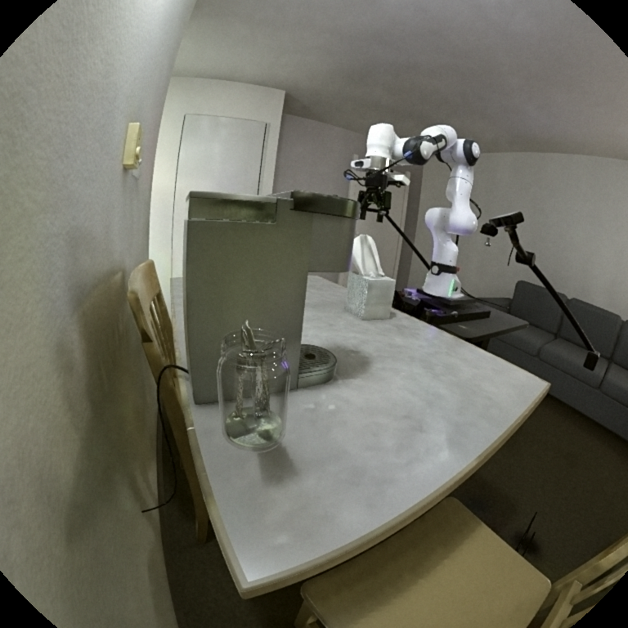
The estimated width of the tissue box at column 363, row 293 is one hundred fifty millimetres.
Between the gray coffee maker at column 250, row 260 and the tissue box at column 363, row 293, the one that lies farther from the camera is the tissue box.
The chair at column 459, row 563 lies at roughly three hundred fifty-four millimetres from the camera.
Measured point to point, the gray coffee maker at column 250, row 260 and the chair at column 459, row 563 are six hundred ninety-six millimetres apart.
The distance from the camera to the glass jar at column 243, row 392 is two hundred sixty-eight millimetres.
